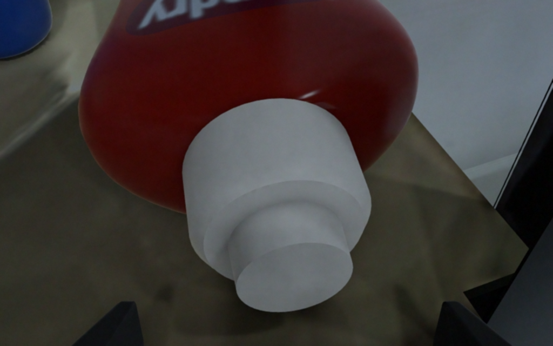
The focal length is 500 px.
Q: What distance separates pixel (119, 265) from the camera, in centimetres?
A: 14.7 cm
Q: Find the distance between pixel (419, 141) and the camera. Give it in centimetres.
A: 18.2 cm
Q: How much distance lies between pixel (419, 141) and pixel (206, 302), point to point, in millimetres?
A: 96 mm
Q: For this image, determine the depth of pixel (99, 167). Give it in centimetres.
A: 17.5 cm
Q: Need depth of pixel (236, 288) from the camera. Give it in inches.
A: 4.2 in
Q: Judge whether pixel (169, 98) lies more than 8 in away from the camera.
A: no
